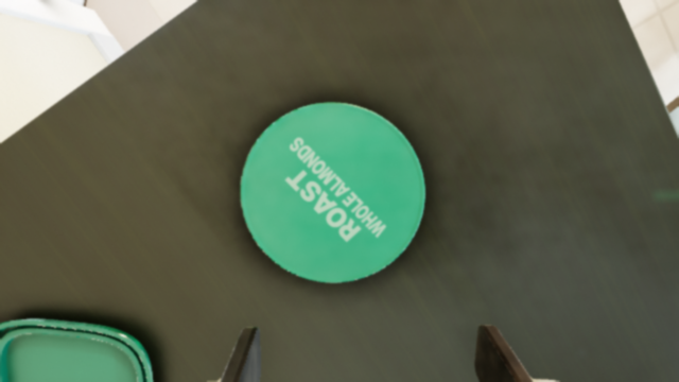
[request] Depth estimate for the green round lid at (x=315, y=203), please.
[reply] 19 centimeters from the camera.
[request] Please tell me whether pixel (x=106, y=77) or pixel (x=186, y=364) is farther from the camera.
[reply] Farther: pixel (x=186, y=364)
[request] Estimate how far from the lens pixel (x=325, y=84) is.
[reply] I'd say 18 centimeters.
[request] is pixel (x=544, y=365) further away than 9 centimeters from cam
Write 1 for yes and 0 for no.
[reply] 1
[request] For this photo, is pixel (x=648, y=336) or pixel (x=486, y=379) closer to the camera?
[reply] I'd say pixel (x=486, y=379).
